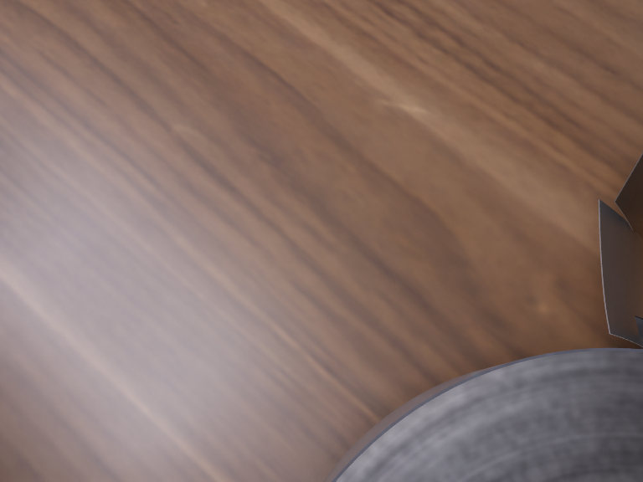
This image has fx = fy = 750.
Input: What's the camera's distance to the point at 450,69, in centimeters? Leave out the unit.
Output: 21.2
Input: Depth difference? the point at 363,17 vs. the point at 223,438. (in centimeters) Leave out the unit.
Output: 3.0
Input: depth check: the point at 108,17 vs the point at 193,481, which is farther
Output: point at 108,17
